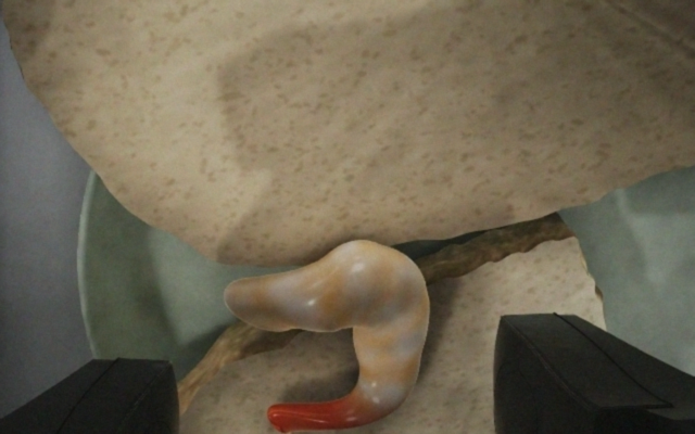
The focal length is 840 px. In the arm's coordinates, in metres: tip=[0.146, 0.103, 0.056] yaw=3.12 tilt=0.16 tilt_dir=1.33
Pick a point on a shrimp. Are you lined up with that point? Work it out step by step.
Shrimp: pixel (368, 283)
Where the gripper would land: (342, 326)
Error right in the image ≈ 0.006 m
Error up in the image ≈ 0.012 m
Image right, in the arm's axes = (cos(yaw), sin(yaw)) = (cos(3.12), sin(3.12)) = (-1.000, 0.022)
Image up, in the arm's axes = (-sin(yaw), cos(yaw)) = (-0.022, -1.000)
Move = error right × image right + error up × image up = 0.006 × (-1.000, 0.022) + 0.012 × (-0.022, -1.000) = (-0.006, -0.012) m
New position = tip + move = (0.146, 0.103) + (-0.006, -0.012) = (0.140, 0.091) m
Distance to move = √((-0.006)² + (-0.012)²) = 0.013 m
Lined up (within 0.02 m)? 0.013 < 0.02, so yes
